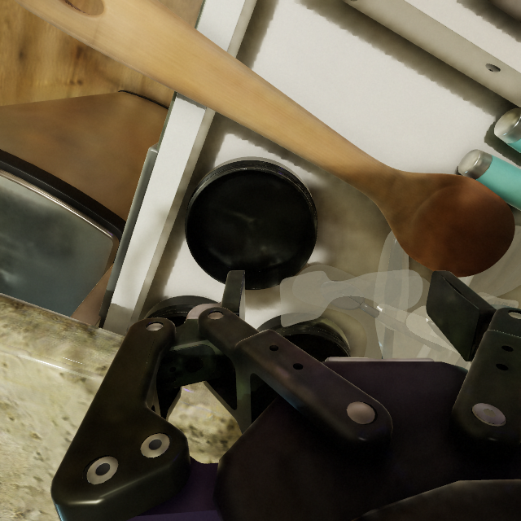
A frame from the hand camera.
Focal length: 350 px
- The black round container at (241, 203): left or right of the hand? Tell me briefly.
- Going by the photo, left.
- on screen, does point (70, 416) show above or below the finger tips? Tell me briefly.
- Point (70, 416) appears below the finger tips in the frame.
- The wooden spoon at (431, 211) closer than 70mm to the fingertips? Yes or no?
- no
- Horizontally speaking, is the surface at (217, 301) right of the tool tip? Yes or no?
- no
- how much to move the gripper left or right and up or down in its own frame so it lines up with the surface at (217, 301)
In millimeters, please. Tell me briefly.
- It's 74mm left and 73mm down.
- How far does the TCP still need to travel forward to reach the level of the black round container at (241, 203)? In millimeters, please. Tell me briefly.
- About 97mm, forward only.
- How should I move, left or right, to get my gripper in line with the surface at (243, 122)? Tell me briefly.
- Left, I think.
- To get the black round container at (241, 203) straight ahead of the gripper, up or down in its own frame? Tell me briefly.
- Move up.
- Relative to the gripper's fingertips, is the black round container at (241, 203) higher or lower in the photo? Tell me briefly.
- The black round container at (241, 203) is higher in the photo.
